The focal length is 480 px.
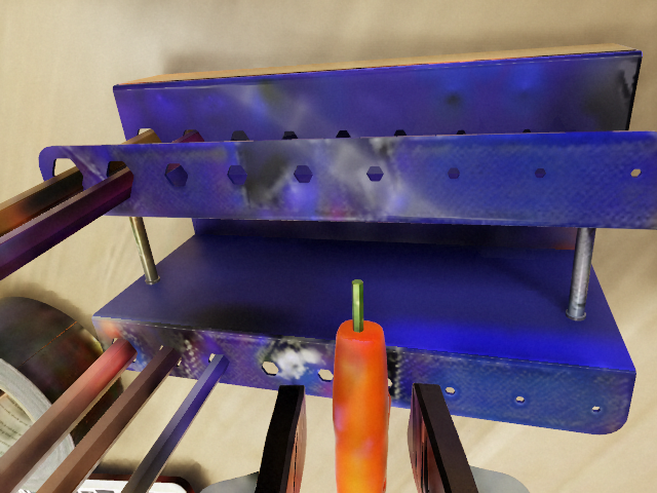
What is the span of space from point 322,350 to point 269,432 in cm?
5.7

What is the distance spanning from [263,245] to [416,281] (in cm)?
8.2

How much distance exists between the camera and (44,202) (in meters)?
0.150

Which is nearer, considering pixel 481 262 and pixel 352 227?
pixel 481 262

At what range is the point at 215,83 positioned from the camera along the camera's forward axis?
18.4cm

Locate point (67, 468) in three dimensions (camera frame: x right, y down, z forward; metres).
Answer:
(-0.075, 0.064, 0.138)

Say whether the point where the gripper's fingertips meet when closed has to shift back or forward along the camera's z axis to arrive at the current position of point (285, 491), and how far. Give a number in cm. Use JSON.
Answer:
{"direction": "back", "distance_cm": 3.5}

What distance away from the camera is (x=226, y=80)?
0.599 ft

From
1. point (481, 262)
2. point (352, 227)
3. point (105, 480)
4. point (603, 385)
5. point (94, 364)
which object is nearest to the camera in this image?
point (603, 385)

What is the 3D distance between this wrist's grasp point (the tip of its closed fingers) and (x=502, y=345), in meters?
0.053

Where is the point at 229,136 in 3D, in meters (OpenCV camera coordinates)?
(-0.039, -0.044, 0.192)

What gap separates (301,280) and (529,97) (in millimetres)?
109

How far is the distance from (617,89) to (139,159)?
0.151m

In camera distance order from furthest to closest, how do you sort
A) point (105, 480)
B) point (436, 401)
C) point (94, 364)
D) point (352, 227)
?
point (105, 480)
point (352, 227)
point (94, 364)
point (436, 401)

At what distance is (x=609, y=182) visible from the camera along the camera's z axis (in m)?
0.118

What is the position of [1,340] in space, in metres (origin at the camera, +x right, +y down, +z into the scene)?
(-0.194, 0.056, 0.285)

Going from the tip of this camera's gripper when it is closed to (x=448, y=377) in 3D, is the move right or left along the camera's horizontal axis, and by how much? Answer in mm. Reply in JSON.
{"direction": "right", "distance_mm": 31}

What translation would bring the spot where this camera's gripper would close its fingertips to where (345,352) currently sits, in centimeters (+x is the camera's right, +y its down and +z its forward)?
(-0.3, -1.9, -1.4)

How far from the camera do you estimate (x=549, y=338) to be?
0.502 feet

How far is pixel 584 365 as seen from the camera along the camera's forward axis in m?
0.141

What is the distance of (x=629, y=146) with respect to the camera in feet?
0.373

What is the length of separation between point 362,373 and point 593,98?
114 millimetres

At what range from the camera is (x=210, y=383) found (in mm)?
168

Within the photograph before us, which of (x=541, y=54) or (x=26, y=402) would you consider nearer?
(x=541, y=54)

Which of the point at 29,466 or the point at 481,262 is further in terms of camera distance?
the point at 481,262

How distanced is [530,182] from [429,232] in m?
0.099

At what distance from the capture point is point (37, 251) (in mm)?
127
